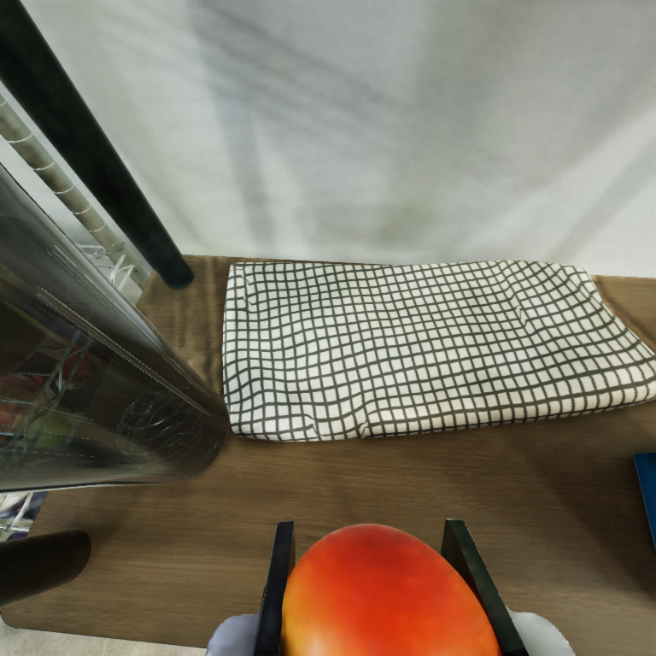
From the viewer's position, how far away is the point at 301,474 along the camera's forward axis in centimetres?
20.8

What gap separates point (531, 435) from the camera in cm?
22.0

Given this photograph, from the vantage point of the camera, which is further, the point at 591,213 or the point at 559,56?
the point at 591,213

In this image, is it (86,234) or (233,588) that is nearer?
(233,588)

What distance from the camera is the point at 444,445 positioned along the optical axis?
21.7cm

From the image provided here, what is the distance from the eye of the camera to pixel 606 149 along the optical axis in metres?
0.278

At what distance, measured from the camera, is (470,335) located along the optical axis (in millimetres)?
249

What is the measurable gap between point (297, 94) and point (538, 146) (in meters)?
0.236

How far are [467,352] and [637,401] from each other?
13.0cm

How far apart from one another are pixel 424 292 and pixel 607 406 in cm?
16.5

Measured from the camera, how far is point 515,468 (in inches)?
8.22

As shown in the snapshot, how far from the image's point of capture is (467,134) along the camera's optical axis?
0.276 m

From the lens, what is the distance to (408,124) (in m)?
0.273

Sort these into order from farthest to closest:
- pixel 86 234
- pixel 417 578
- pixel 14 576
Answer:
pixel 86 234
pixel 14 576
pixel 417 578

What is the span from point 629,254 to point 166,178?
60.1 centimetres

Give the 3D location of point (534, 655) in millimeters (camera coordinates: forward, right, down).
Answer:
(72, 52, 82)

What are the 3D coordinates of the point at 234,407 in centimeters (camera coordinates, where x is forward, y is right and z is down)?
(21.7, -7.1, 6.0)

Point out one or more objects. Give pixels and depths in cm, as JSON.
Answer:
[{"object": "white patterned cloth", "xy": [350, 339], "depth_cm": 24.5}]
